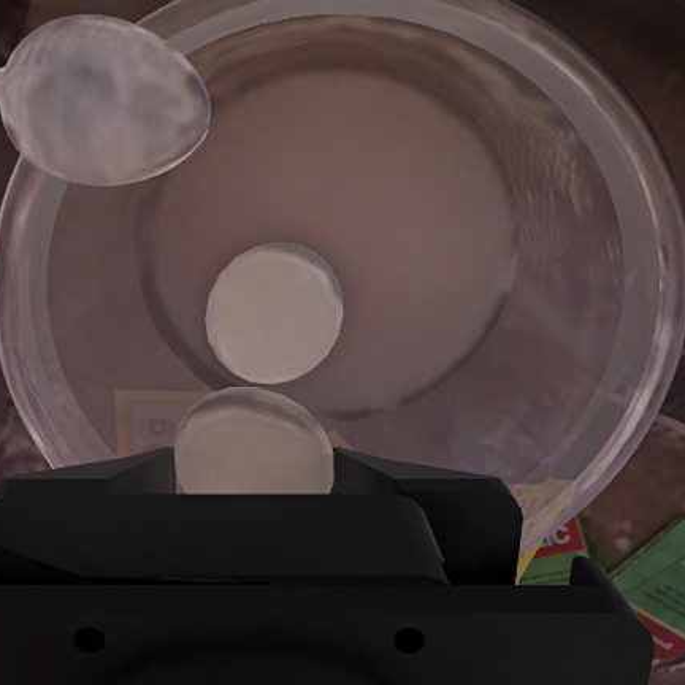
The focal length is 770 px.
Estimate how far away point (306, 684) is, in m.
0.090
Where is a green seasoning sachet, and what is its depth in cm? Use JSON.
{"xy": [671, 579], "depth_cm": 34.7}
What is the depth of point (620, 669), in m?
0.097
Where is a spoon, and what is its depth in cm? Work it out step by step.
Position in the image: (75, 68)
Edge pixels: (14, 145), (79, 14)
Size in the image = sqrt((79 - 14)^2 + (145 - 14)^2) = 146 px
Actual size: about 3.4 cm
Distance = focal length * actual size / size in the image = 770 * 3.4 / 146 = 17.9 cm
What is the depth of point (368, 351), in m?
0.273
